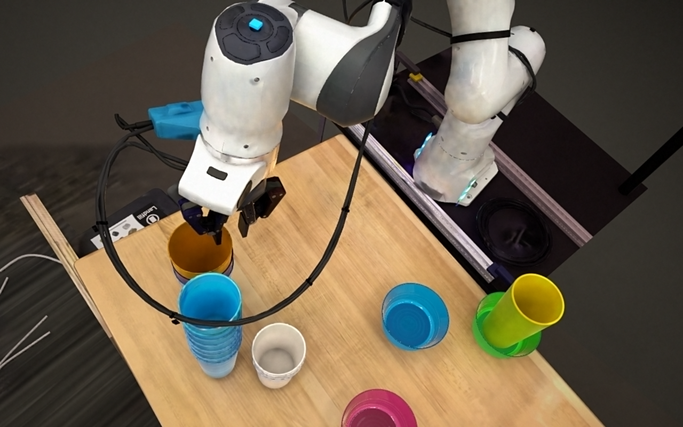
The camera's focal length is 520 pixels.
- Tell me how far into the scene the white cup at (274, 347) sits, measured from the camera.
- approx. 0.83 metres
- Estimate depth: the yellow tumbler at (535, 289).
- approx. 0.87 metres
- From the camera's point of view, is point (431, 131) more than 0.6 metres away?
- yes
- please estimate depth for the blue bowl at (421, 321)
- approx. 0.93 metres
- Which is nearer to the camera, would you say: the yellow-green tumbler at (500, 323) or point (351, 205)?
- the yellow-green tumbler at (500, 323)
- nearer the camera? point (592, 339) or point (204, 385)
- point (204, 385)
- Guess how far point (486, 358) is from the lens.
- approx. 0.92 metres
